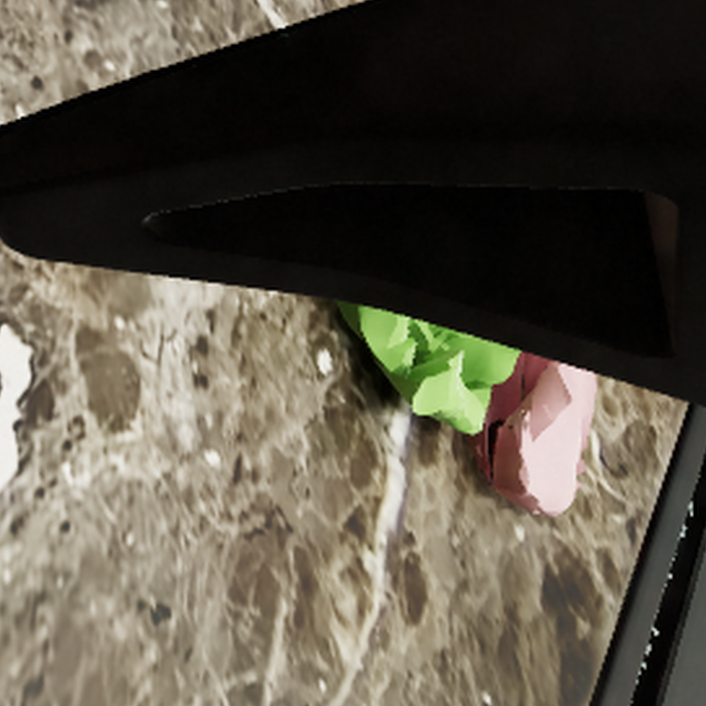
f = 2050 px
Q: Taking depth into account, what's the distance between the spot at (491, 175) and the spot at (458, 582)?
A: 241mm
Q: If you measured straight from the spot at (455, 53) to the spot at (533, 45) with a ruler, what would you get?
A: 7mm
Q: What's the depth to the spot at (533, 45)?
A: 157mm
